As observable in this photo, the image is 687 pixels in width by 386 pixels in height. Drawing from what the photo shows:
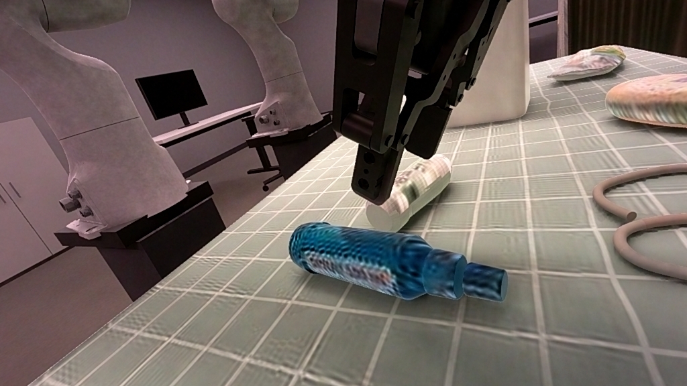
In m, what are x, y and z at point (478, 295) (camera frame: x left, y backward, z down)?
(-0.073, -0.170, 0.055)

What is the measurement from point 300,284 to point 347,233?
0.205 feet

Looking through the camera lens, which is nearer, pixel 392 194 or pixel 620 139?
pixel 392 194

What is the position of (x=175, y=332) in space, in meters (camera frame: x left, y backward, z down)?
(0.127, -0.239, 0.105)

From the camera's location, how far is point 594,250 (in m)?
0.20

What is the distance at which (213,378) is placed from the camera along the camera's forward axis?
0.19 metres

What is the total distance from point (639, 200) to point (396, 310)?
197 millimetres

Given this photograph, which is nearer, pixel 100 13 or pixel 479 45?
pixel 479 45

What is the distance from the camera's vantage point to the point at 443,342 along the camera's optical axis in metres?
0.17

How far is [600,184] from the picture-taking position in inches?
9.80

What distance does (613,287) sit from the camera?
6.69 inches

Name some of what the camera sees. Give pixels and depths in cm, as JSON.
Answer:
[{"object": "white snack bag", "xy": [608, 59], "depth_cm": 55.5}, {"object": "blue bottle", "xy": [341, 249], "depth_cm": 21.7}]

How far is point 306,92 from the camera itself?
0.87 metres

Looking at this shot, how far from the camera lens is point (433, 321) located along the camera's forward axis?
18.3 cm

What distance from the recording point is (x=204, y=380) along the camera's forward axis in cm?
18.9

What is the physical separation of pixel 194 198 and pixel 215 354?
39.5 centimetres

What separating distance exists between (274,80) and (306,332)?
76.3 cm

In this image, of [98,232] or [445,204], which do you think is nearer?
[445,204]
